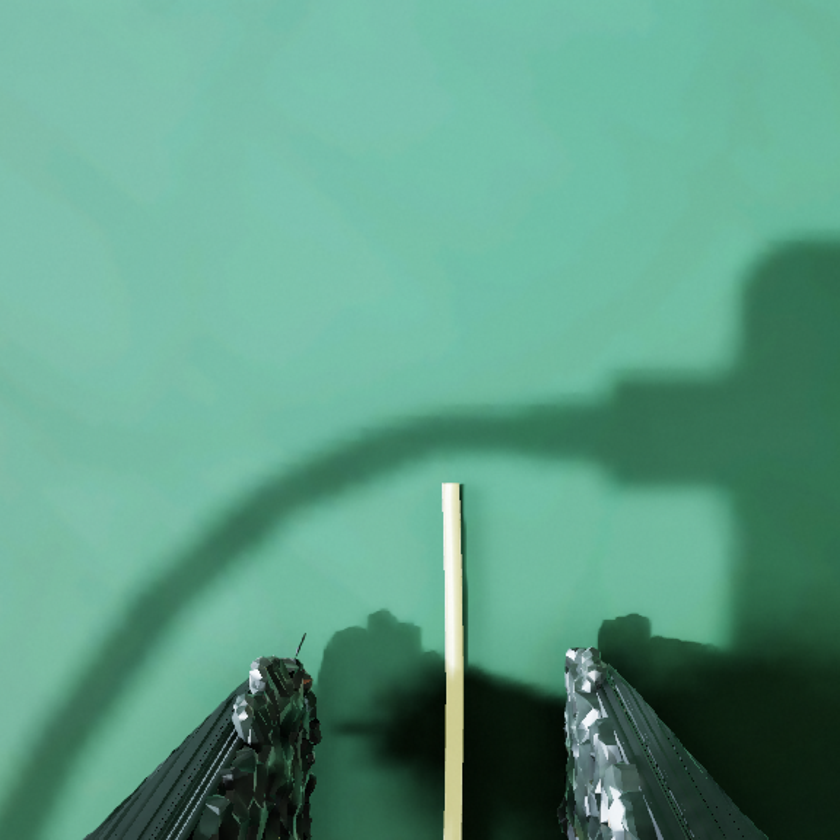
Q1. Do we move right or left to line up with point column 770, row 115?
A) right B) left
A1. A)

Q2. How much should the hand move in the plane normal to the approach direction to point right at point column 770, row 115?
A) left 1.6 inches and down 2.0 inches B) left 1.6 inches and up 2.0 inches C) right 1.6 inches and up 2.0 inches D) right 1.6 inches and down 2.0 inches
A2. C)

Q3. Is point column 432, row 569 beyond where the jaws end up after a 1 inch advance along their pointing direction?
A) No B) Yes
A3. A)

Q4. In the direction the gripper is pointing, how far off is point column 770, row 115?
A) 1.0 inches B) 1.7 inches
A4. B)

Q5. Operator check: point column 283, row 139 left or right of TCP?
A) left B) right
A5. A)

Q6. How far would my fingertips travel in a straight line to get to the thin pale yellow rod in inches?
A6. 0.6 inches.

